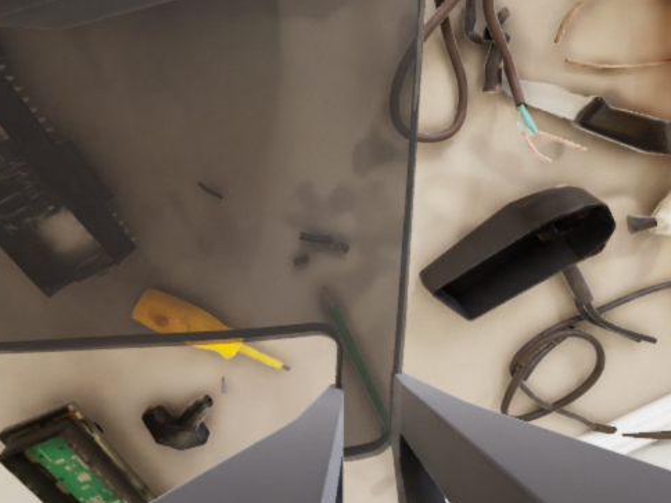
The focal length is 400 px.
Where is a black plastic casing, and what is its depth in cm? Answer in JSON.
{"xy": [494, 257], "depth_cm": 28.8}
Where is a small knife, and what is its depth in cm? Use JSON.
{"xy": [552, 101], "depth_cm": 24.8}
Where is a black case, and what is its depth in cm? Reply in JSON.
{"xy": [90, 496], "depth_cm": 30.0}
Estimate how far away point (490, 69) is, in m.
0.23
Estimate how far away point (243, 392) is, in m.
0.31
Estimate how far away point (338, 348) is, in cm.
8.2
